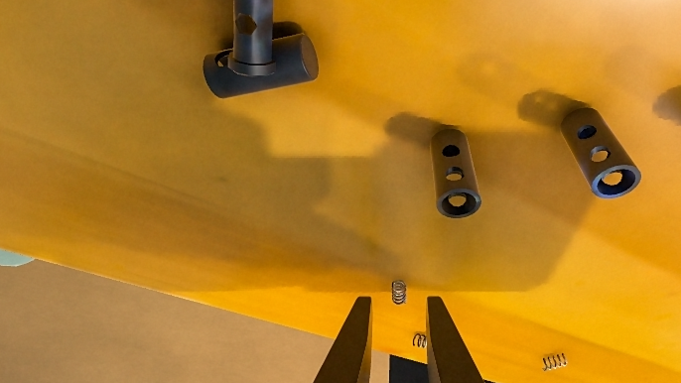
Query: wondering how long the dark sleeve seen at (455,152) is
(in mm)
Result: I'd say 19 mm.
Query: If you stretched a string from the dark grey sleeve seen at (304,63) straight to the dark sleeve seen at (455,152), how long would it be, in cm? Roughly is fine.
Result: Roughly 4 cm.
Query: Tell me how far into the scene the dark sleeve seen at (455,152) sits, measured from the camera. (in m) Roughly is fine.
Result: Maybe 0.09 m.
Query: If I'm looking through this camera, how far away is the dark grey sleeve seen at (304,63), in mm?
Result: 67 mm or so.
